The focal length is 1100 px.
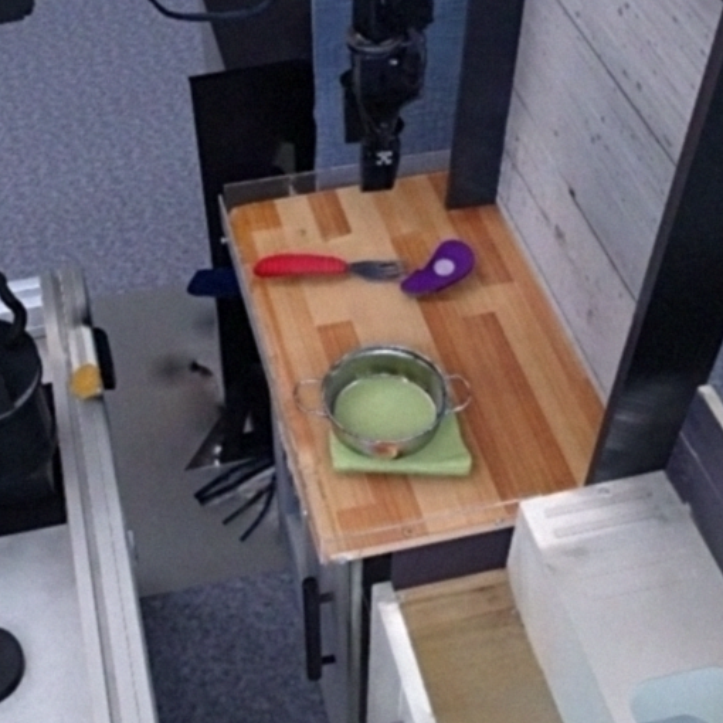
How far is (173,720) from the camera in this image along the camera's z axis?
47.69 inches

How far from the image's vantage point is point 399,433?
83.1cm

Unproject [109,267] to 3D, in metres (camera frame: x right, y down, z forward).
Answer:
(-0.394, -0.147, 1.696)

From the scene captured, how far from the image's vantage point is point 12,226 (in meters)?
1.76

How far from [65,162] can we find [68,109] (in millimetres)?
151

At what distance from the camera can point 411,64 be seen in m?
0.75

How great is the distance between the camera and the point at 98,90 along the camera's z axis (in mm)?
2007

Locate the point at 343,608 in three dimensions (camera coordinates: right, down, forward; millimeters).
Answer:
(-15, 199, 882)

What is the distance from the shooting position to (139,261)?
1.71 meters

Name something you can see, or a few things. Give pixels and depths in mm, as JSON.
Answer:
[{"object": "purple toy eggplant", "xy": [455, 254], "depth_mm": 948}, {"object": "fork", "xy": [285, 267], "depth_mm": 943}, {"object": "silver metal container", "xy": [352, 366], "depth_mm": 851}]

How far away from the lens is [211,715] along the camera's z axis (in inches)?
47.92

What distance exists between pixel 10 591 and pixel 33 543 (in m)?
0.04

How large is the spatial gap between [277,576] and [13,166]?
0.94 m

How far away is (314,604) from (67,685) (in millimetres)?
238

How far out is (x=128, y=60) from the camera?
6.792 ft
